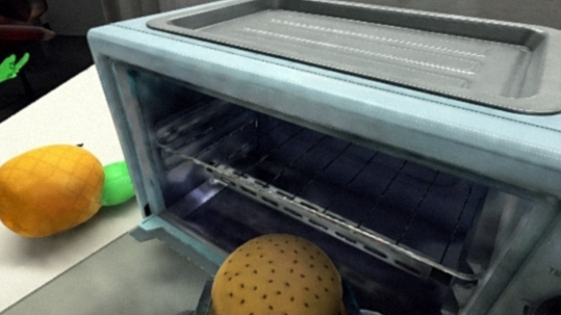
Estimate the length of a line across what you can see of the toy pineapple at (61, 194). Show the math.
True size ≈ 8.1 cm
Endpoints: (45, 145), (72, 226)
Size in pixels = √((72 − 45)² + (226 − 145)²) = 85 px
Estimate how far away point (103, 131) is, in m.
0.510
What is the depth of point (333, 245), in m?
0.294
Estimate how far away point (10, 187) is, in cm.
28.5
